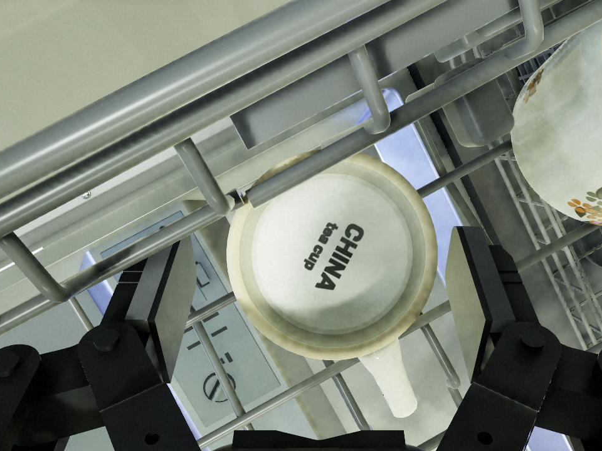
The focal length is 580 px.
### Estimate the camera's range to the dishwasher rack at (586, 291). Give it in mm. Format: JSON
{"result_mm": 497}

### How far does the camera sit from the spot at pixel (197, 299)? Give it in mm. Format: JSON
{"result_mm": 541}

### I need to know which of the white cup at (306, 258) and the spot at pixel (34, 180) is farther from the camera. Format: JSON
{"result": "white cup at (306, 258)"}

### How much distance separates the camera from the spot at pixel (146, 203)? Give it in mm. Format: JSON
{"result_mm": 524}

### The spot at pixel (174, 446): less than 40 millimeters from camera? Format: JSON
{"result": false}

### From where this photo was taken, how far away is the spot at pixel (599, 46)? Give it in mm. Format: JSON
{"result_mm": 147}

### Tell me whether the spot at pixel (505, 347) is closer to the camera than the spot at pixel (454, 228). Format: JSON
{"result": true}

